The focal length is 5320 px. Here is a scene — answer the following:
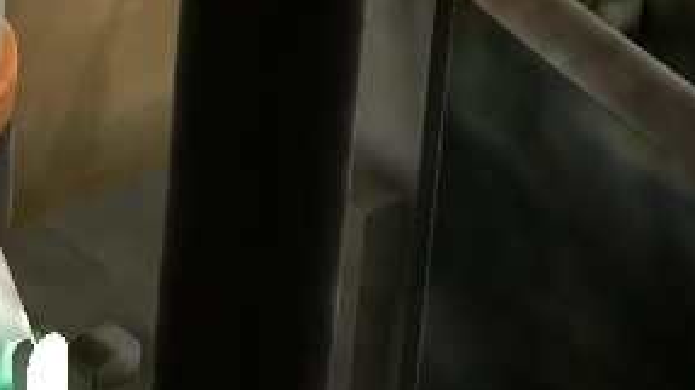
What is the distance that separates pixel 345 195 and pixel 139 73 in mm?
853

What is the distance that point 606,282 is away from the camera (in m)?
1.745

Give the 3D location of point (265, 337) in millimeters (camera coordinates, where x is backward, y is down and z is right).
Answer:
(-923, 25, -14)

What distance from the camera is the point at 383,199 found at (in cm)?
183.3

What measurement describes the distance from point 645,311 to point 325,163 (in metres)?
0.835

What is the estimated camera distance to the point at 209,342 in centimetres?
92.4

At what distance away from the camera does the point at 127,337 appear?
195.4 cm

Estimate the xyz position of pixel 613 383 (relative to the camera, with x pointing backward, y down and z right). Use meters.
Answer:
(-1.761, 0.062, 0.088)

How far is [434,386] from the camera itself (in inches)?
72.21

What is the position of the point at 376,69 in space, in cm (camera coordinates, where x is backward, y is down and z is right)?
(-182.6, -4.3, 1.0)

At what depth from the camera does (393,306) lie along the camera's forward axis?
1861mm

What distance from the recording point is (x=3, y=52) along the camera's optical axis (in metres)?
1.405

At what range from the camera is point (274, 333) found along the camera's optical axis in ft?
3.026

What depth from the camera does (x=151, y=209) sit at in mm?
1919
